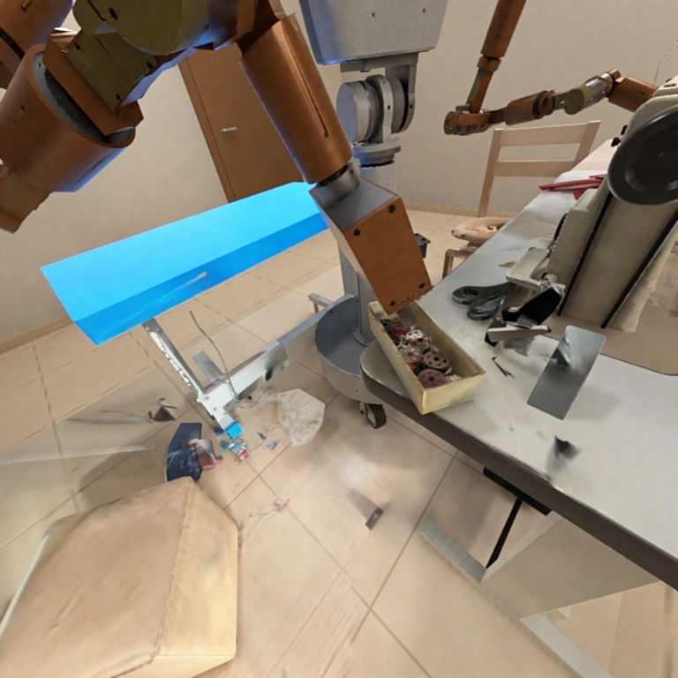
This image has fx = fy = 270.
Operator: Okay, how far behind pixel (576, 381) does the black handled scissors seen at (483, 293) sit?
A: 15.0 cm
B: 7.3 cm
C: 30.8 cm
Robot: A
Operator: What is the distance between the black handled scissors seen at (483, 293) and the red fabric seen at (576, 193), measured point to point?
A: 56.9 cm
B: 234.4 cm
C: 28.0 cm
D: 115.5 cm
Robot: A
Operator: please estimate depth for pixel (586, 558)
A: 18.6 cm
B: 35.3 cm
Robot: B
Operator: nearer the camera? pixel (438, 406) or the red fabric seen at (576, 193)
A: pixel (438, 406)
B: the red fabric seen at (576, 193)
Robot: A
